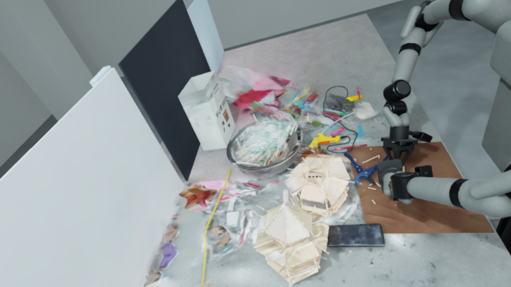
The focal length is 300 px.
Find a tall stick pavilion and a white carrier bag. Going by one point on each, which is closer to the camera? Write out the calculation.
Tall stick pavilion: pixel (299, 233), depth ~ 81.8 cm
White carrier bag: pixel (210, 104), depth ~ 138.4 cm
Compare the depths: 81.8 < 138.4
Answer: tall stick pavilion
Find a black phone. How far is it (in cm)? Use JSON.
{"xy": [365, 232], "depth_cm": 94.4}
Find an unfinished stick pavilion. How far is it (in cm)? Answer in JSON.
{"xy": [333, 193], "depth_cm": 97.8}
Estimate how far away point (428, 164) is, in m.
1.065
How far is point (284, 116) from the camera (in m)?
1.399
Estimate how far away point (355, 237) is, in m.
0.943
